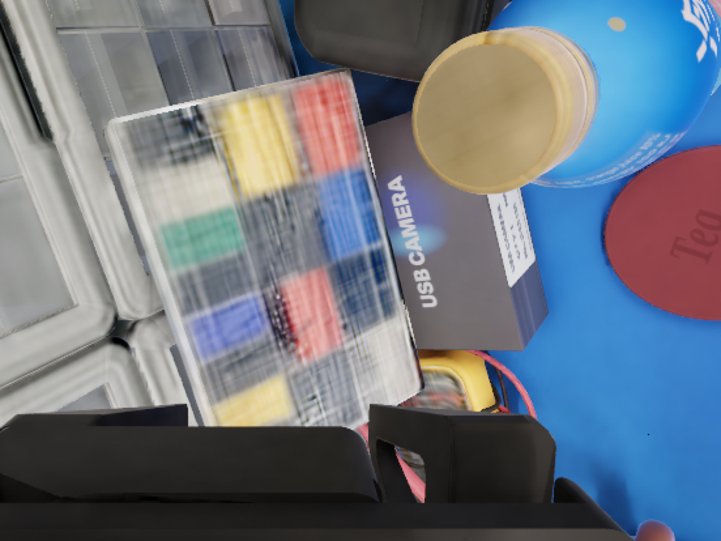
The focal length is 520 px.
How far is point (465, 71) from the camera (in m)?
0.09
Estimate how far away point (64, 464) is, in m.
0.09
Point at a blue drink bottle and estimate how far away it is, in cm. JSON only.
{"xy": [669, 47], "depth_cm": 11.3}
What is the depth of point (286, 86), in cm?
25.6
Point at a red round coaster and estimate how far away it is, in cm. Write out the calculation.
Pixel: (682, 256)
Edges: (695, 147), (695, 318)
Span in pixels = 318 - 147 = 171 px
Physical span ≈ 8.6 cm
Distance = focal length · physical span / span in pixels = 520 · 8.6 / 171 = 26.2 cm
